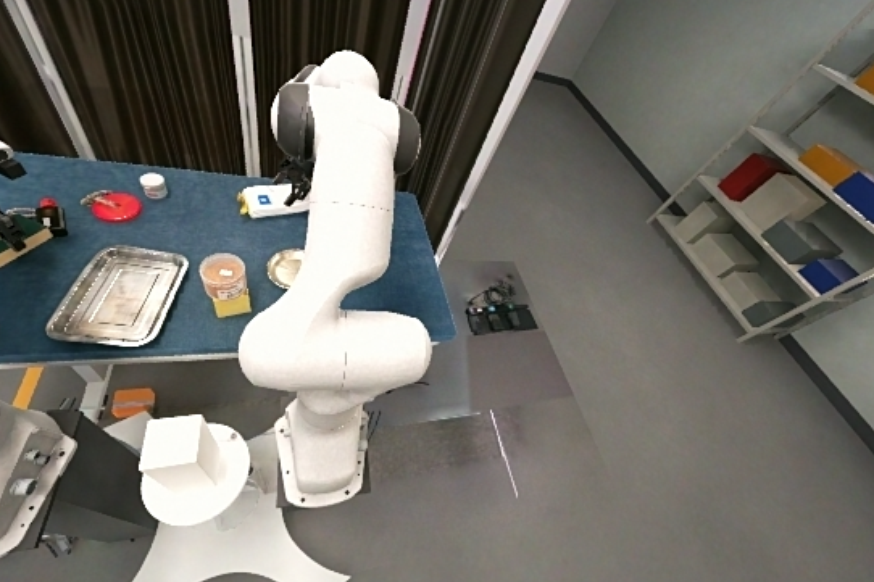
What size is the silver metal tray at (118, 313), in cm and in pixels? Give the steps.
True size ~ 19.9 cm
Opposite edges: (76, 278), (164, 317)
Size in the image = sqrt((164 - 76)**2 + (317 - 278)**2) = 96 px
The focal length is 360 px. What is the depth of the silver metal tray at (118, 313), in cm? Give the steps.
Distance from the camera = focal length * true size / size in the image = 360 * 19.9 / 96 = 74.6 cm
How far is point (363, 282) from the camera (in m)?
0.47
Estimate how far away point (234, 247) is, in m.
0.96
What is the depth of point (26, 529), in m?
0.54
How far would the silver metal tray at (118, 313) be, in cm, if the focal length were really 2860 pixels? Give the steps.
Distance from the camera = focal length * true size / size in the image = 2860 * 19.9 / 96 = 592.9 cm
